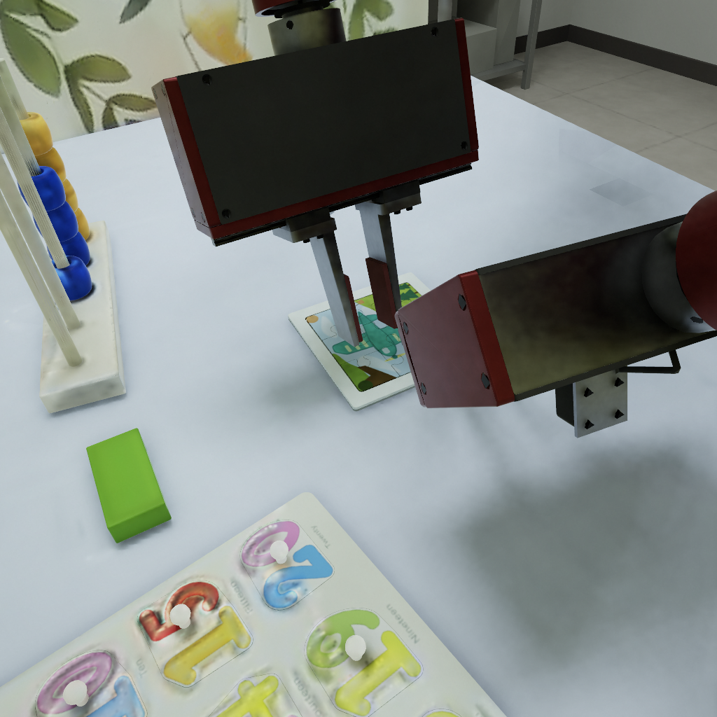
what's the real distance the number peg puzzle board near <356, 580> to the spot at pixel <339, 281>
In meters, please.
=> ~0.159m
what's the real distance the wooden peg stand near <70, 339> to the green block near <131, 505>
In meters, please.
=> ~0.128m
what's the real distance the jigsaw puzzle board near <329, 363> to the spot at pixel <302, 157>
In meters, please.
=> ~0.142m
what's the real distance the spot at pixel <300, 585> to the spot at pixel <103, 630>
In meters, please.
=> ~0.089m
